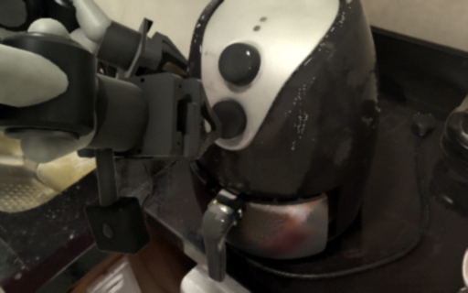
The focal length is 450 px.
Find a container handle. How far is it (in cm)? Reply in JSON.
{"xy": [219, 213], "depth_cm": 55.8}
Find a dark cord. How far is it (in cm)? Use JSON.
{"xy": [424, 120], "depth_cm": 79.3}
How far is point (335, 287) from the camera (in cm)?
59.3
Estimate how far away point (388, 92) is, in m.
0.89
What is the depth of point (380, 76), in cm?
93.5
